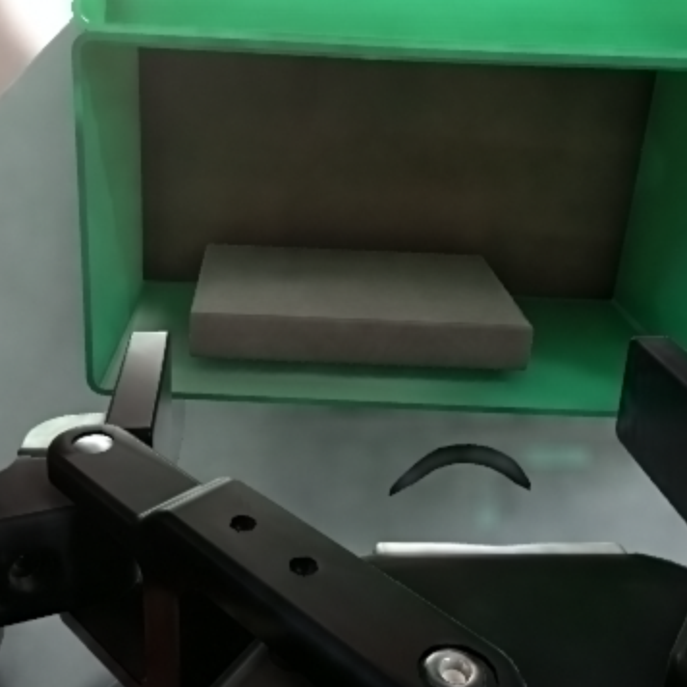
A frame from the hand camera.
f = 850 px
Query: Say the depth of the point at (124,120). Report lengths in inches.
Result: Approximately 8 inches.
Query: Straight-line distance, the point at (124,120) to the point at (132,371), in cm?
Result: Approximately 9 centimeters.
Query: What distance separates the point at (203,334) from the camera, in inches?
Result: Approximately 7 inches.
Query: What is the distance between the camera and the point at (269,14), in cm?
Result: Approximately 17 centimeters.
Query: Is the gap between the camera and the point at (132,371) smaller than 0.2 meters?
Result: Yep.
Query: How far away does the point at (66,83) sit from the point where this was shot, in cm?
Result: Approximately 21 centimeters.
